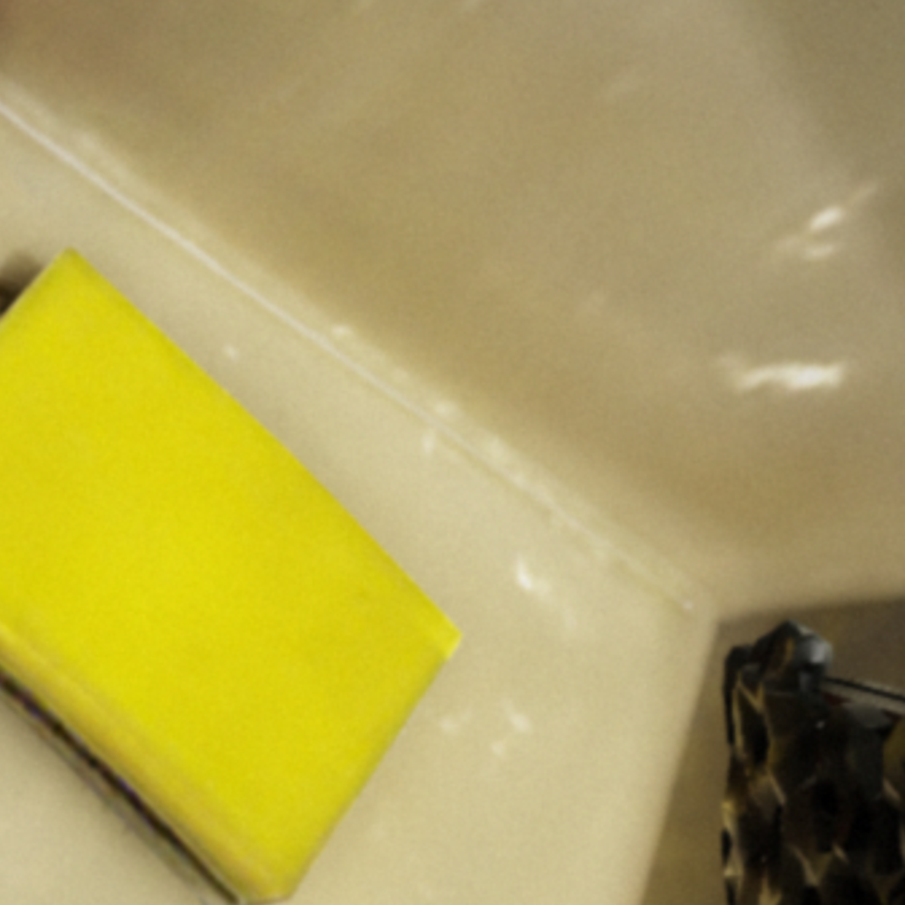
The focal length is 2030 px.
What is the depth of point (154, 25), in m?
0.405
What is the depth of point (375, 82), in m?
0.393
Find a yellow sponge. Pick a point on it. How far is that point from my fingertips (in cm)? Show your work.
Where the fingertips would meet: pixel (169, 794), depth ≈ 9.9 cm
Yellow sponge: pixel (30, 537), depth ≈ 39.4 cm
Ahead = object depth - fingertip depth = 39.4 - 9.9 = 29.5 cm
Right of the fingertips ≈ -4.0 cm
Down from the fingertips ≈ -0.5 cm
Distance = sqrt(ahead^2 + right^2 + down^2) = sqrt(29.5^2 + (-4.0)^2 + (-0.5)^2) = 29.8 cm
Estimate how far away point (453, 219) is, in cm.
41.8
